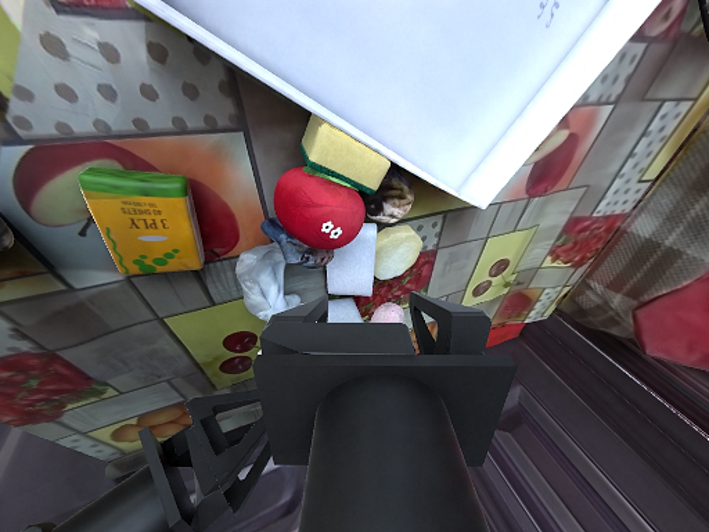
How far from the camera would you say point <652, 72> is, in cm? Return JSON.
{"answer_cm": 28.0}
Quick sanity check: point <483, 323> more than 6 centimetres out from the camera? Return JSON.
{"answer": true}
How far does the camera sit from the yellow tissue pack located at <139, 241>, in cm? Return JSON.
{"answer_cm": 17.4}
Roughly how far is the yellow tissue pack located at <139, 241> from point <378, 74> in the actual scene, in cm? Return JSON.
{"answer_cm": 20.7}
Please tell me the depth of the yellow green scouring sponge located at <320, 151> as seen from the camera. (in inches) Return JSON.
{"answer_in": 6.4}
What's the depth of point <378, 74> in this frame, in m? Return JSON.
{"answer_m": 0.181}
